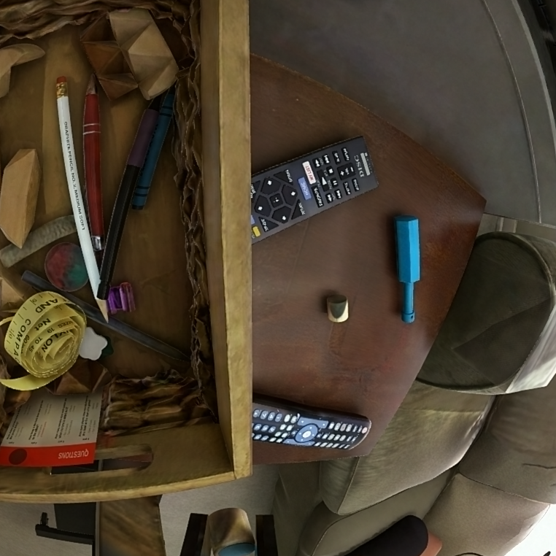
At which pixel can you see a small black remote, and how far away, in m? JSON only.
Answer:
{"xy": [271, 209], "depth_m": 0.219}

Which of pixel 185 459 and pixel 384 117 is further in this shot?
pixel 384 117

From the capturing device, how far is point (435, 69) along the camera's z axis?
278mm

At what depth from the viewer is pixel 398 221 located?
269 mm

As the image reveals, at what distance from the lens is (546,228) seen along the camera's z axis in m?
1.035

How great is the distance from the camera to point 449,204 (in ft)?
1.002

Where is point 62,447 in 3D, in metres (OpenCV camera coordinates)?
(-0.137, 0.106, 0.145)

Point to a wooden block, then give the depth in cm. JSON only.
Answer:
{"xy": [20, 207], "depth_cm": 14.3}

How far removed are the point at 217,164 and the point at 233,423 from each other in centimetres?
11.7

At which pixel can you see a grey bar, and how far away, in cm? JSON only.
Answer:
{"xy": [125, 330], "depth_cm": 20.4}

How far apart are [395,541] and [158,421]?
1.191 m

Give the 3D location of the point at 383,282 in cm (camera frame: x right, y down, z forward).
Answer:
(10.5, 0.3, 30.1)

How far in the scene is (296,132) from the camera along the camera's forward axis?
22.6 centimetres

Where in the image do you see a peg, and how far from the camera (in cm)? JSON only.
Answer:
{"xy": [234, 527], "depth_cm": 9.4}

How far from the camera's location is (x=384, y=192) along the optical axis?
27.0 cm

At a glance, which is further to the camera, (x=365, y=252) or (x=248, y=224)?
(x=365, y=252)

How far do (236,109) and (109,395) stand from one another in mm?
215

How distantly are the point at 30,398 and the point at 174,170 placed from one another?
21.0 cm

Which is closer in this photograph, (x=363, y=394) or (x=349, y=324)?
(x=349, y=324)

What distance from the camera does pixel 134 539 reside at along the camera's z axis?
236 millimetres

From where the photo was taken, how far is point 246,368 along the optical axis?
5.23 inches
